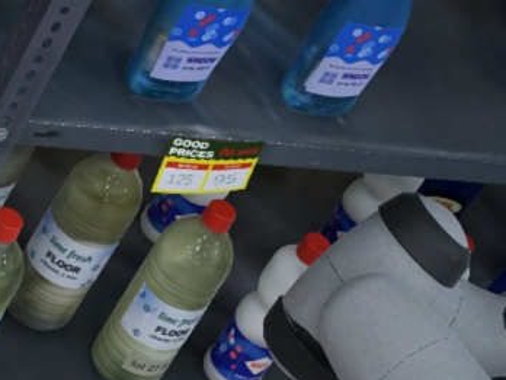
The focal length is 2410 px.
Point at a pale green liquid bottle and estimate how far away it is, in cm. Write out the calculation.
Position in the image: (128, 334)
Edges: (131, 283), (196, 324)
Size in the image = sqrt((196 - 131)^2 + (324 - 283)^2) = 77 px
True size: about 7.9 cm
Distance = focal length * true size / size in the image = 2410 * 7.9 / 77 = 247.3 cm
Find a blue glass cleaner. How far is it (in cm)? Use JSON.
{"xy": [368, 41], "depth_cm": 227.4}
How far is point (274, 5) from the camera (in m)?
2.443
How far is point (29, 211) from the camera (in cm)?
267.4
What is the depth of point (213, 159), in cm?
225.5
